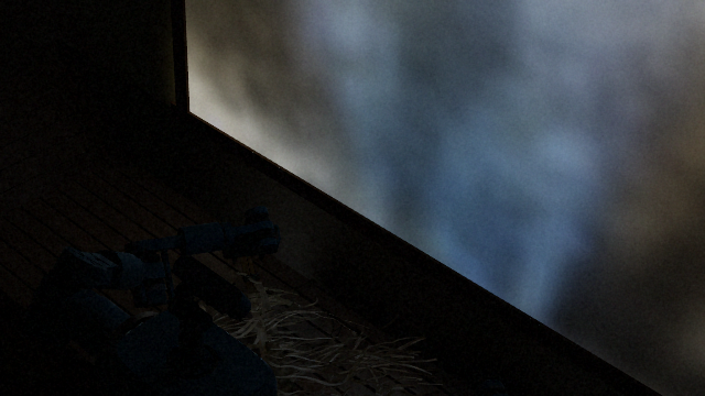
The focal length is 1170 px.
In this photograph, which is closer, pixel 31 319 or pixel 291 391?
pixel 31 319

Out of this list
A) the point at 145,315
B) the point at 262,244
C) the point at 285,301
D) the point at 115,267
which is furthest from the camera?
the point at 285,301

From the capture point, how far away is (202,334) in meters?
2.001

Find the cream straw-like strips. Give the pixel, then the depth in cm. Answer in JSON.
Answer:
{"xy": [266, 332], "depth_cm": 290.2}

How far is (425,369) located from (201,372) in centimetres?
98.5

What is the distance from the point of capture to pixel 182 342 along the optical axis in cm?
199.0

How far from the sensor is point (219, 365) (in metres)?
2.032

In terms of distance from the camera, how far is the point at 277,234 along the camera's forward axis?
296.1 centimetres

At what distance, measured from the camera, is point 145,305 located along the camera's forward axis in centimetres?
264.5

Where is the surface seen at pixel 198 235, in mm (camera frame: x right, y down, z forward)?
(-356, 88, 2708)

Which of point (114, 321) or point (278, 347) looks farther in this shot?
point (278, 347)

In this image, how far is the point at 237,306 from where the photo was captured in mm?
1928

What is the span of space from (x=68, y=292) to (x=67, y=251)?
0.260 ft

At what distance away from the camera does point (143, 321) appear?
83.56 inches

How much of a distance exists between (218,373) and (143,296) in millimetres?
650

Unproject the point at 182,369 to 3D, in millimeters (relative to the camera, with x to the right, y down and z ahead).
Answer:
(-294, 296, 2021)

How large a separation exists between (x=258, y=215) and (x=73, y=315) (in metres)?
0.677

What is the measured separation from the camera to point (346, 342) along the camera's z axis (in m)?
2.891
